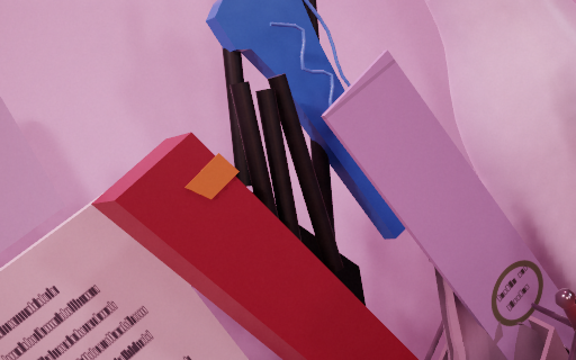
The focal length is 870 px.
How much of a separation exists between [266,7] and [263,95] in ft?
0.110

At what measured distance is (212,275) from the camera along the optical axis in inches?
9.57

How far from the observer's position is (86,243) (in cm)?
24.5

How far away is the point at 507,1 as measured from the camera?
0.318m

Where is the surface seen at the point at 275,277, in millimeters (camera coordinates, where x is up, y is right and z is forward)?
(-29, -4, 255)

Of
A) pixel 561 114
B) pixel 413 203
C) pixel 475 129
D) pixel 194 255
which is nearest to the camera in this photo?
pixel 194 255

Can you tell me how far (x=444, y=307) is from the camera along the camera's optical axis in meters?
0.290

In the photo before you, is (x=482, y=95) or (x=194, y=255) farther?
(x=482, y=95)

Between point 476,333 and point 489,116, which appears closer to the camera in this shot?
point 476,333

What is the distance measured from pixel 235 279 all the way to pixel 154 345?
3.2 cm

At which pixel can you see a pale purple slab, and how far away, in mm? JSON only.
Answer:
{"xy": [361, 122], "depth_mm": 259}

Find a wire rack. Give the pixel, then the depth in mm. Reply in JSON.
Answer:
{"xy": [547, 333], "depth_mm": 299}

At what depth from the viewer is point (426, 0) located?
1.106ft

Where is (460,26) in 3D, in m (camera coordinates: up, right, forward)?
(0.058, 0.065, 0.328)

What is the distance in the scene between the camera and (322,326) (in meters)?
0.263

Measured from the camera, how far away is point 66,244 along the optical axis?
0.795 feet

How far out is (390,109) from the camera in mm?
267

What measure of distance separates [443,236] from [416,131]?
3.6cm
